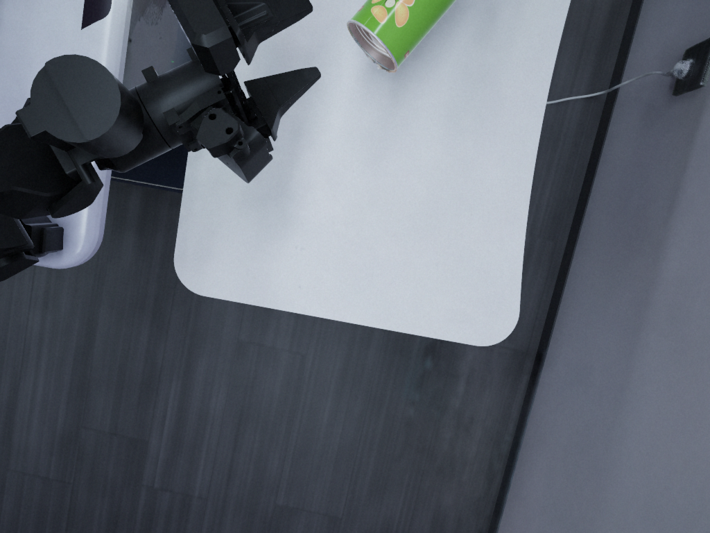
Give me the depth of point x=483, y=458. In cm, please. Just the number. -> 139
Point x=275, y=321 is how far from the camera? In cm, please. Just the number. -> 136
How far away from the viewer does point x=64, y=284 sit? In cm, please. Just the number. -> 136
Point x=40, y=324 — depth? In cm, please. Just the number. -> 138
